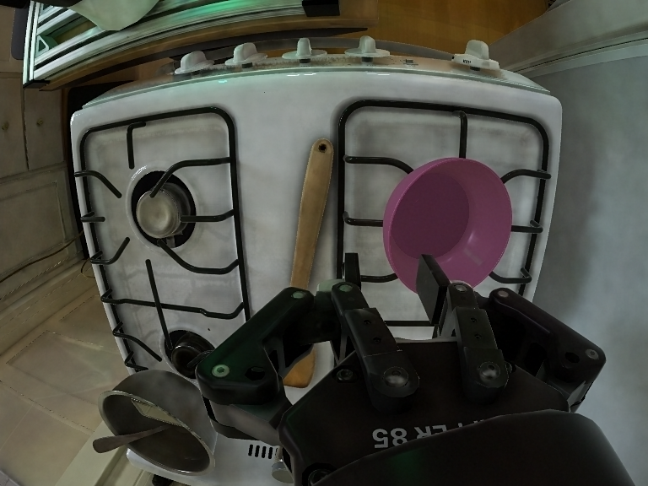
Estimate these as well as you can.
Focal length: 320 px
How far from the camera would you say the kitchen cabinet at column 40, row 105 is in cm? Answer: 101.7
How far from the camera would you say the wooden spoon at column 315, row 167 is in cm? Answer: 29.1
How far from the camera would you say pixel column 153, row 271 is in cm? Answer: 39.4
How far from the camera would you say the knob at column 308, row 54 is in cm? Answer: 30.0
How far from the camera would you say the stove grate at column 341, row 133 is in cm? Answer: 29.1
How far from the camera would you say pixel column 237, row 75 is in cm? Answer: 30.2
